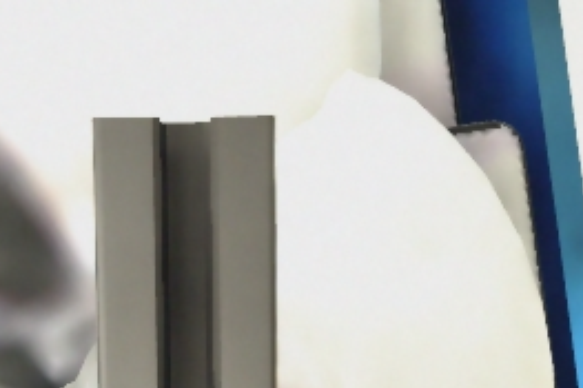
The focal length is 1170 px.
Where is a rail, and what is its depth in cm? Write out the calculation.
Location: (178, 229)
Edge pixels: (97, 378), (278, 376)
Span in pixels = √((278 − 97)² + (378 − 376)²) = 181 px
True span ≈ 2.0 cm
Depth = focal length × true span ÷ span in pixels = 1170 × 2.0 ÷ 181 = 12.9 cm
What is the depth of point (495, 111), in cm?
23.7
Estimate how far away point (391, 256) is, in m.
0.182
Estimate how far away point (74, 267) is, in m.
0.183
